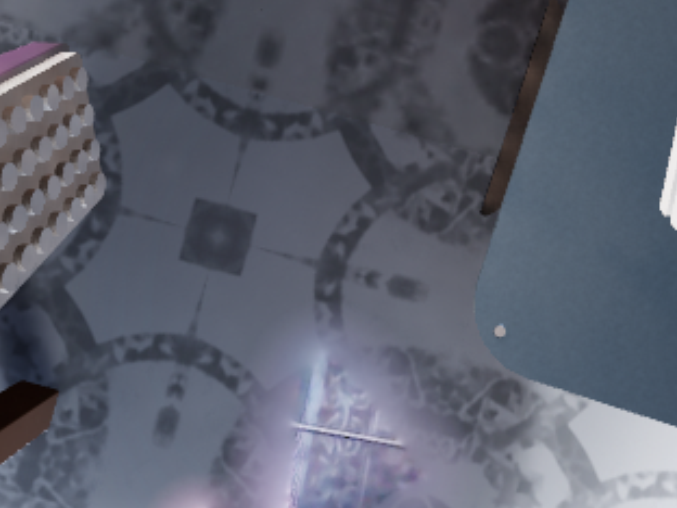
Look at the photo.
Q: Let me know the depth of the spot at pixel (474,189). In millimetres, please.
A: 869
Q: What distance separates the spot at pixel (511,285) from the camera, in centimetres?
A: 62.4
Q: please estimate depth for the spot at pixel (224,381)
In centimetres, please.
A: 93.3
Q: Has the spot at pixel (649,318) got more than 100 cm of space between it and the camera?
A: no
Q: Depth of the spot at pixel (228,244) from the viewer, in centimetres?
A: 90.7
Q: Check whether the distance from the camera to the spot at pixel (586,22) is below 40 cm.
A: no
